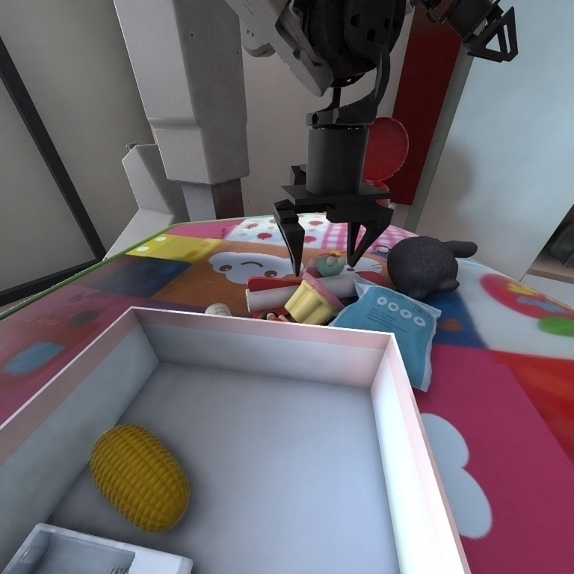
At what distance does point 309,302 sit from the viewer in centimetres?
21.4

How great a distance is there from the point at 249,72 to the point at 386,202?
3.501 feet

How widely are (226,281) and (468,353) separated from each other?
0.289 metres

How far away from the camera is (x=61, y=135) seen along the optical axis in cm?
108.4

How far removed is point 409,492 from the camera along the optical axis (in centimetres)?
10.7

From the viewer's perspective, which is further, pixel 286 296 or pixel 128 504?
pixel 286 296

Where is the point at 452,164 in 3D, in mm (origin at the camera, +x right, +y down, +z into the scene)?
(651, -481, 895)

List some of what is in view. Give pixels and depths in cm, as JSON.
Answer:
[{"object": "yellow fluted toy", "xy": [312, 312], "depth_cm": 21.7}, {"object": "dark grey plush keyring", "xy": [421, 261], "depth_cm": 25.4}, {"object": "yellow toy corn", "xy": [137, 477], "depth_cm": 11.5}]

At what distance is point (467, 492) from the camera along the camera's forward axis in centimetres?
13.4

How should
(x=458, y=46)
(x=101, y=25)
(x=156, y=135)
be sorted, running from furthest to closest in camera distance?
1. (x=101, y=25)
2. (x=458, y=46)
3. (x=156, y=135)

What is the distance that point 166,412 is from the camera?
170 millimetres

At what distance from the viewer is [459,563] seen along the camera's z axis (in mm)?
71

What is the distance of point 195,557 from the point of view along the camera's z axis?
11.3 centimetres

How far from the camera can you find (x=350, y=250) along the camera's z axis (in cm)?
30.5

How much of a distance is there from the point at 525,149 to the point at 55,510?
1285mm

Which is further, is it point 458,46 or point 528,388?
point 458,46

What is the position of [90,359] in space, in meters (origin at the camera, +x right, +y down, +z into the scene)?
(-0.122, 0.045, 0.141)

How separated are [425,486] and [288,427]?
0.294 ft
